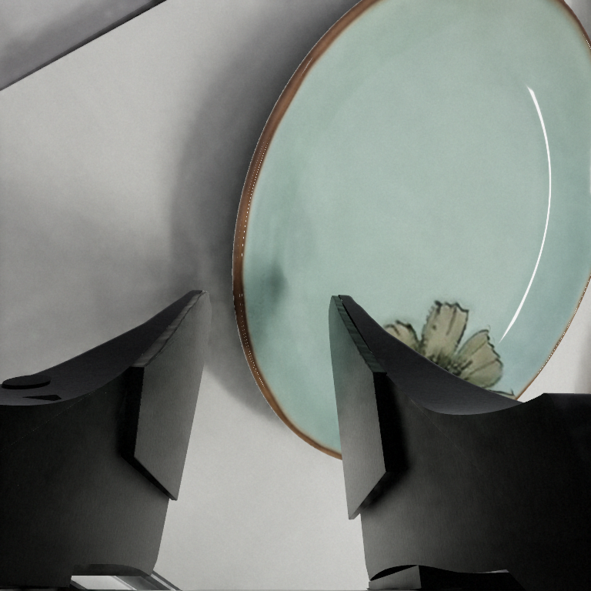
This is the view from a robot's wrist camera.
Estimate the real-world distance between the point at (x=94, y=210) and the point at (x=384, y=396). No need to be exact. 4 inches
Find the depth of the point at (x=322, y=126). No need to be exact. 6 inches
Determine whether the point at (x=73, y=402) is positioned at a distance of less than 1 inch from the camera. True or false? False
Based on this photo, what's the distance between the point at (x=73, y=402) and the point at (x=503, y=138)? No need to be exact. 8 inches
Give me the depth of the point at (x=94, y=210). No need to be exact. 5 inches
What depth would a depth sensor at the camera report for the point at (x=503, y=138)? No need to be exact. 8 inches
How far back from the lens is the point at (x=589, y=67)? No need to be exact. 7 inches
